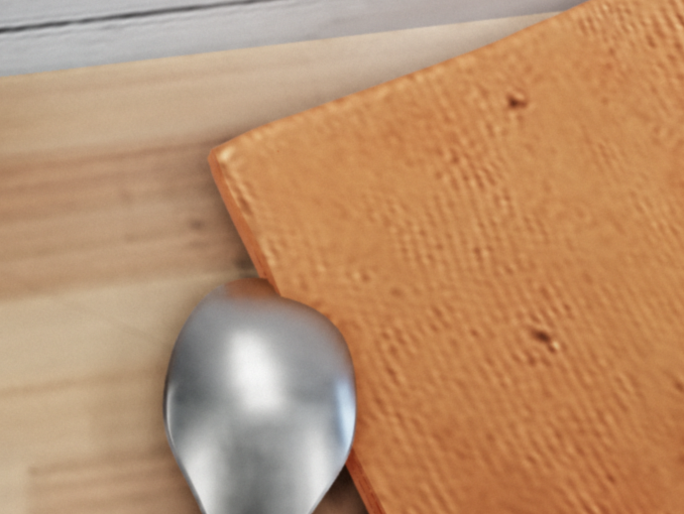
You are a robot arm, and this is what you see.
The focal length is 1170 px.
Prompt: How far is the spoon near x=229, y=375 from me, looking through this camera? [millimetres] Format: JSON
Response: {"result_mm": 183}

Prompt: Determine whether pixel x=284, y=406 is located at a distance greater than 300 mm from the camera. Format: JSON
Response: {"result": false}

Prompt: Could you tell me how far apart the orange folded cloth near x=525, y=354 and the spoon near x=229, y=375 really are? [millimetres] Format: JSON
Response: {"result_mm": 49}

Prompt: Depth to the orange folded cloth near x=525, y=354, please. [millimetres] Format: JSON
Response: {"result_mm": 194}

